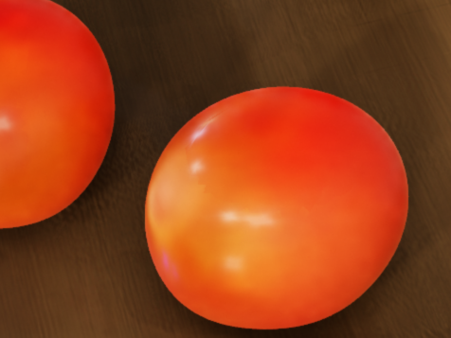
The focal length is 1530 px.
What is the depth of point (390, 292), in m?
0.41
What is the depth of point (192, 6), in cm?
46.9
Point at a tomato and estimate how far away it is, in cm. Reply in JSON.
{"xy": [275, 200], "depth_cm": 36.1}
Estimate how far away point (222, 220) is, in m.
0.36
